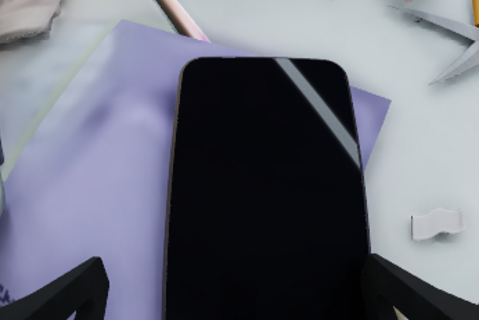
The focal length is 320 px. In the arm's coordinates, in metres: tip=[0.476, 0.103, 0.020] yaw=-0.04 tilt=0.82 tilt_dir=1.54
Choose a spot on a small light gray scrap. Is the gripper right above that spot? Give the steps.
Small light gray scrap: at (445, 225)
Where the gripper would land: (234, 274)
Error right in the picture ~ 0.093 m
Error up in the picture ~ 0.013 m
Picture right, in the arm's axes = (cos(yaw), sin(yaw)) = (cos(-0.04), sin(-0.04)) = (0.999, -0.040)
Picture up, in the arm's axes = (-sin(yaw), cos(yaw)) = (0.040, 0.999)
Move = error right * picture right + error up * picture up = 0.093 * (0.999, -0.040) + 0.013 * (0.040, 0.999) = (0.093, 0.009) m
Goal = tip + move = (0.476, 0.103) + (0.093, 0.009) = (0.569, 0.112) m
Length of the move = sqrt(0.093**2 + 0.009**2) = 0.093 m
Lined up (within 0.02 m)? 0.093 >= 0.02, so no
